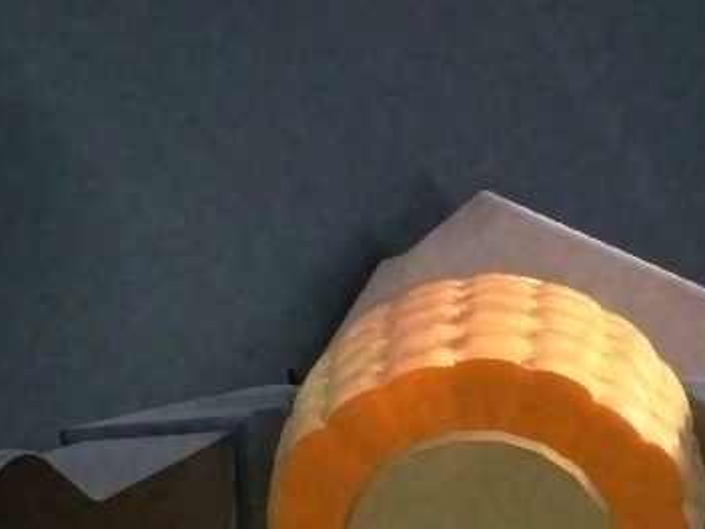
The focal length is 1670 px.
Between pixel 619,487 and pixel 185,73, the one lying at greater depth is pixel 185,73.
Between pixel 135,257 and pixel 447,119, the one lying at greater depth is pixel 447,119.
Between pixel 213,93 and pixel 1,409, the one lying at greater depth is pixel 213,93.
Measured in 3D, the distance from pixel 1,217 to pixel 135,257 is 3 cm.
